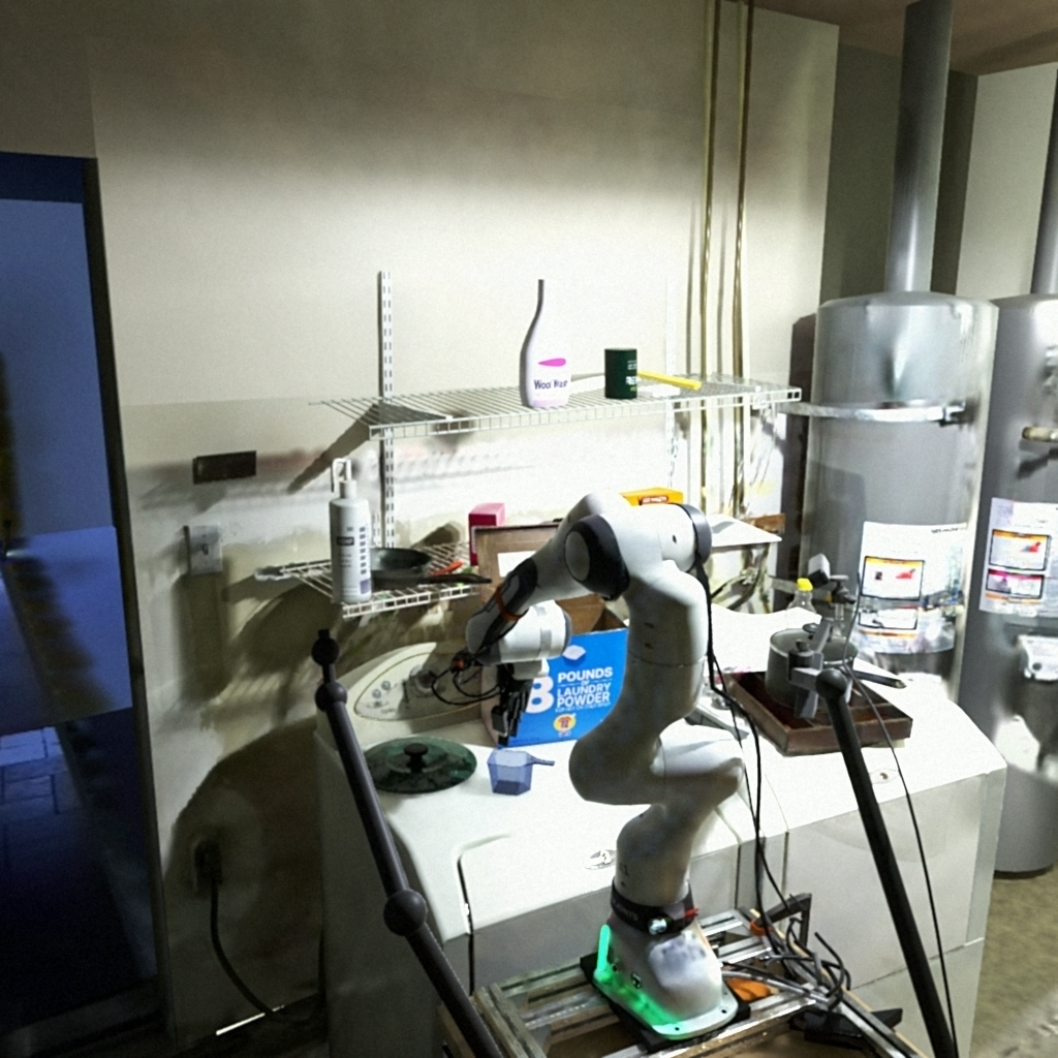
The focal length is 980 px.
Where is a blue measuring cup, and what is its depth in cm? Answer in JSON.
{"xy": [517, 774], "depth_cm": 184.7}
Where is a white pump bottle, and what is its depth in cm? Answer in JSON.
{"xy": [354, 515], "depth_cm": 198.4}
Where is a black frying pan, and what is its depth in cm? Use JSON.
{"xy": [385, 574], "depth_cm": 207.9}
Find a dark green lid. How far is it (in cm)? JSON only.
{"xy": [401, 767], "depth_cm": 194.9}
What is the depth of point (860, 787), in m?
1.415
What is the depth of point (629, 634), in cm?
134.3
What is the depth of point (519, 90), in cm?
236.0
